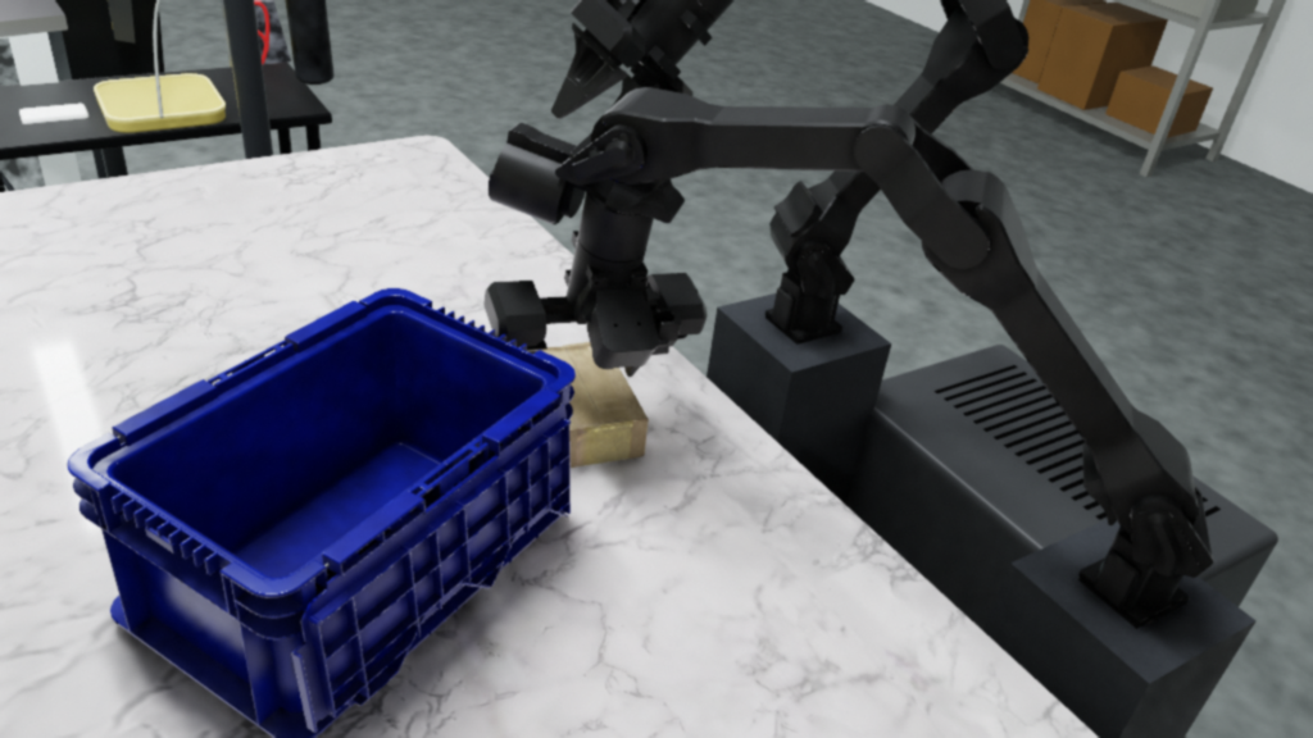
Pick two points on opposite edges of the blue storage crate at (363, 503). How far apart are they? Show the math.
Actual span ≈ 34.9 cm
Edges: (123, 629), (574, 393)
Span in pixels = √((574 − 123)² + (629 − 393)²) = 509 px
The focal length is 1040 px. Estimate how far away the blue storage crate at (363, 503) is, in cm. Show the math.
Depth = focal length × actual span ÷ span in pixels = 1040 × 34.9 ÷ 509 = 71.3 cm
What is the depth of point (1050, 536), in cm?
104.7
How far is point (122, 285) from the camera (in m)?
1.09
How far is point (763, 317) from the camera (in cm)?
117.2
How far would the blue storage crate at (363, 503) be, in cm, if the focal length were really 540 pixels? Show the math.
Depth = focal length × actual span ÷ span in pixels = 540 × 34.9 ÷ 509 = 37.0 cm
